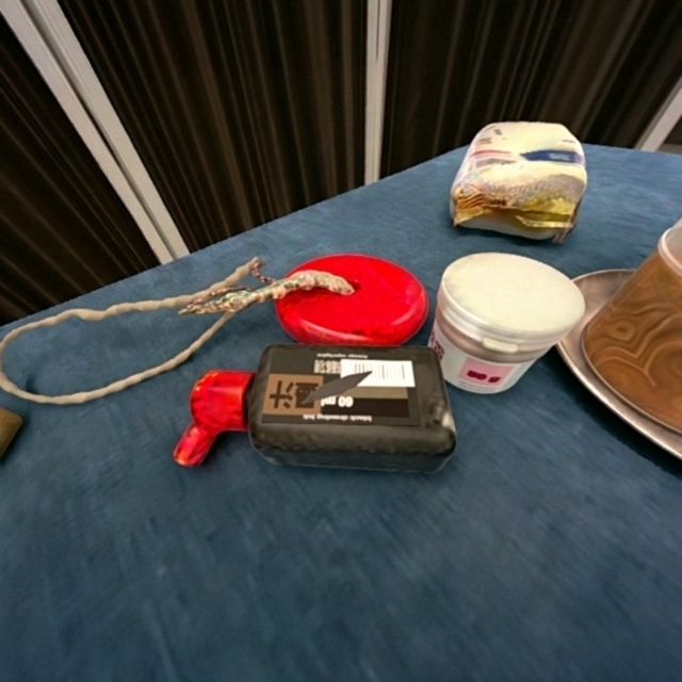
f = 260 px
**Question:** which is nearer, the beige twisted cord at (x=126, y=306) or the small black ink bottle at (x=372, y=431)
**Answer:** small black ink bottle

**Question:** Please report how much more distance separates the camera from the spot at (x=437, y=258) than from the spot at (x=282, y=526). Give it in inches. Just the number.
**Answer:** 4.4

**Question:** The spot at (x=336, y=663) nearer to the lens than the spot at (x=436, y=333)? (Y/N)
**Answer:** Y

